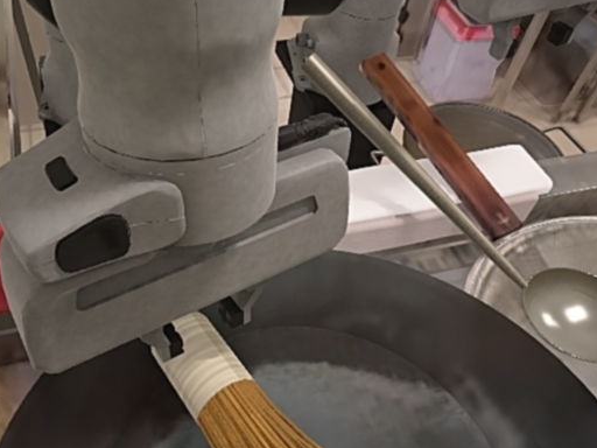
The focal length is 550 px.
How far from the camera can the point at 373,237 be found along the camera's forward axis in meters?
0.679

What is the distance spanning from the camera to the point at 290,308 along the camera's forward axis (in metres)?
0.481

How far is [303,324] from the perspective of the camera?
1.584ft

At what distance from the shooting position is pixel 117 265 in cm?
23.8

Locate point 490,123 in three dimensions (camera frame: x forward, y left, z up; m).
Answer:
(1.120, -0.370, 0.192)

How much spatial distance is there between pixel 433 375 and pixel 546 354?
89 millimetres

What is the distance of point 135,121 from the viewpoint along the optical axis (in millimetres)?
204

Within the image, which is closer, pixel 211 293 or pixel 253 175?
pixel 253 175

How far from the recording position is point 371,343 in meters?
0.484

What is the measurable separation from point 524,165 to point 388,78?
216 mm

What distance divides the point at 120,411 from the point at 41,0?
293 mm

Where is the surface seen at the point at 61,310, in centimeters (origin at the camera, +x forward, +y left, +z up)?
(24.3, 11.1, -4.1)

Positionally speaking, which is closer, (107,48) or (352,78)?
(107,48)

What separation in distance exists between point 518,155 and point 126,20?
701 millimetres

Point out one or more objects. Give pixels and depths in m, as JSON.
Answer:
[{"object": "long metal ladle", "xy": [573, 298], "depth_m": 0.675}]

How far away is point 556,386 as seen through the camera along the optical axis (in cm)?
43.4

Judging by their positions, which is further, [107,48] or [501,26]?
[501,26]

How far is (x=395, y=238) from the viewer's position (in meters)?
0.697
